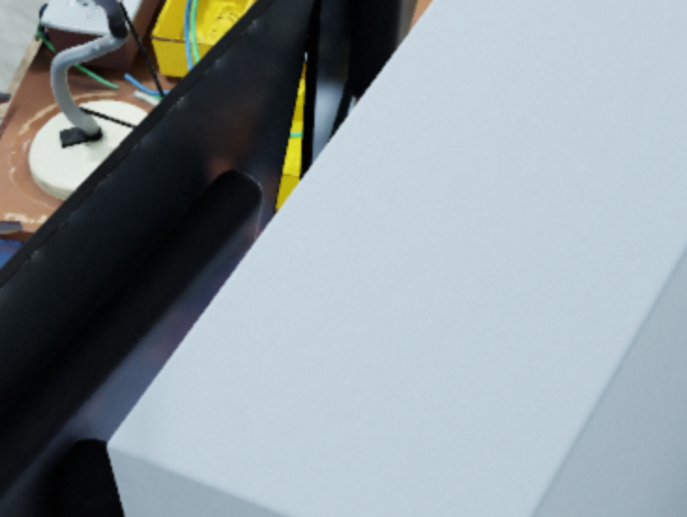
Operator: Is point (238, 90) nearer the camera than point (365, 444), or is it the reverse?
Robot: point (365, 444)
Operator: Distance of point (257, 413) from the lens?
Robot: approximately 113 cm
Operator: dist point (238, 90) to point (236, 383)?
Robot: approximately 29 cm
Operator: Calculate the distance from point (433, 358) to point (257, 413).
Robot: approximately 9 cm
Operator: For the log: distance between point (365, 444) and point (109, 173)?
Robot: approximately 24 cm
Operator: What's the depth to point (433, 358)?
Robot: approximately 114 cm
Operator: Guess how far point (109, 173) is from the lens.
Robot: approximately 125 cm
Operator: What depth does the camera see point (236, 383) at?
Robot: approximately 114 cm
